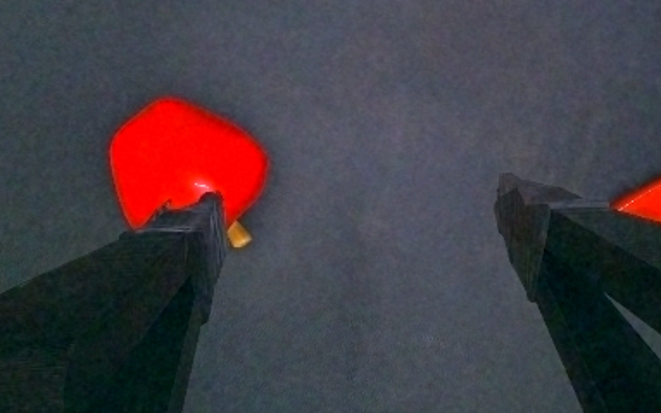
<question>is the camera less than 30 centimetres away from the point at (169, 127)
Answer yes or no.</question>
<answer>yes</answer>
<question>the depth at the point at (85, 147), in cm? Roughly is fine.</question>
<answer>23</answer>
<question>For this image, determine the depth of the point at (635, 57). Measure in cm. Roughly is fine.</question>
<answer>22</answer>
<question>the point at (575, 360) or the point at (468, 247) nearer to camera</question>
<answer>point at (575, 360)</answer>
<question>camera to the point at (503, 387) distance pls
Measure in cm. Roughly is fine.</question>
<answer>25</answer>
<question>Distance between the point at (85, 147) and the point at (468, 247) please
Measure in cm. Roughly is fine.</question>
<answer>15</answer>
<question>Depth estimate for the point at (411, 386), please. Measure in cm. Roughly is fine.</question>
<answer>25</answer>
<question>Can you measure the point at (411, 386) to the point at (503, 387), in cm? Roughly is fine.</question>
<answer>4</answer>
